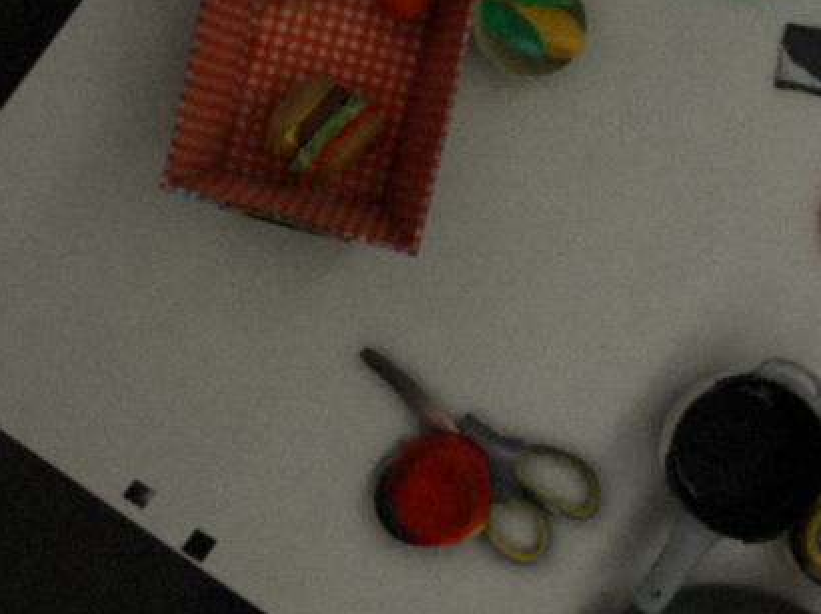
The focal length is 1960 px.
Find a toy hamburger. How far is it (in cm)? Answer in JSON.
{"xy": [329, 139], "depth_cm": 135.1}
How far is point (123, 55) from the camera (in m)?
1.415
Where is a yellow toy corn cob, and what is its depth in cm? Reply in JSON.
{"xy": [523, 17], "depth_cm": 138.8}
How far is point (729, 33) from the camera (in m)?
1.449
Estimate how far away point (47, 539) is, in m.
2.169
